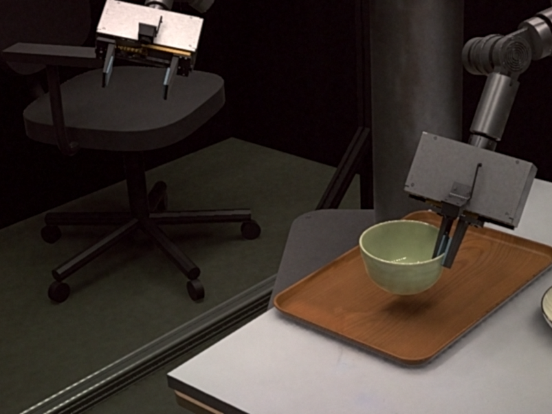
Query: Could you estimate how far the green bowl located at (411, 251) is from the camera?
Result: Approximately 5.0 feet.
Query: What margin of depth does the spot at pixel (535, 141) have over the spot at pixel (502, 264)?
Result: Approximately 4.7 feet.
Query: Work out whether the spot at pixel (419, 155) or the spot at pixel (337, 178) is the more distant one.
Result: The spot at pixel (337, 178).
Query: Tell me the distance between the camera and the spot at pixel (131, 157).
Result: Approximately 9.8 feet.
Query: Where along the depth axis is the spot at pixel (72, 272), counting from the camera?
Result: Approximately 9.6 feet.
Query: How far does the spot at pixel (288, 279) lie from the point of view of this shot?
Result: Approximately 6.9 feet.
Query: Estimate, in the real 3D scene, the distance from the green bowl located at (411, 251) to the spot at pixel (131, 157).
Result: Approximately 5.2 feet.
